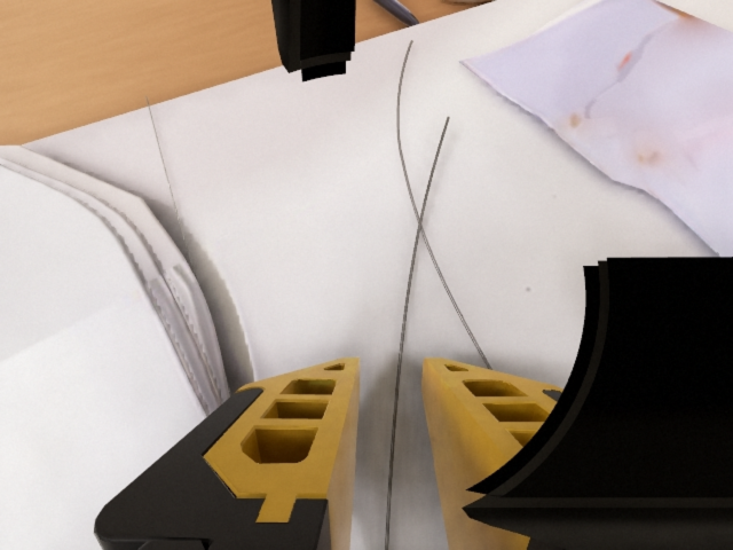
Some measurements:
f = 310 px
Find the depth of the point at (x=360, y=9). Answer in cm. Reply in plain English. The camera is separated from the point at (x=360, y=9) by 17 cm.
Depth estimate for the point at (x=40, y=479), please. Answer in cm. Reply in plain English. Along the camera's viewing axis, the point at (x=40, y=479) is 9 cm out.
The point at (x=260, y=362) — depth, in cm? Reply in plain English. The estimated depth of the point at (x=260, y=362) from the camera is 11 cm.
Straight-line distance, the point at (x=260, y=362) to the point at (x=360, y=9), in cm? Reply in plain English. As the crow flies, the point at (x=260, y=362) to the point at (x=360, y=9) is 19 cm.
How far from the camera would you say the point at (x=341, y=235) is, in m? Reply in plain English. The camera is separated from the point at (x=341, y=235) by 0.13 m.
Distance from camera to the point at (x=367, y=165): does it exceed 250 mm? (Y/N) N
